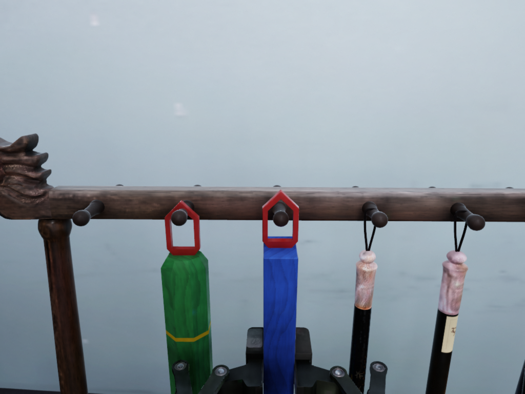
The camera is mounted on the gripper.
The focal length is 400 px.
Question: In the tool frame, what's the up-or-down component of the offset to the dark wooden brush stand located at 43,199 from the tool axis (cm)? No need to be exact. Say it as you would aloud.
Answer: Seven centimetres up.

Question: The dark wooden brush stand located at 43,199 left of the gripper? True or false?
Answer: True.

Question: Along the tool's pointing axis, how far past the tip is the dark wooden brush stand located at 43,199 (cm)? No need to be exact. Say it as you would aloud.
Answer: One centimetre.

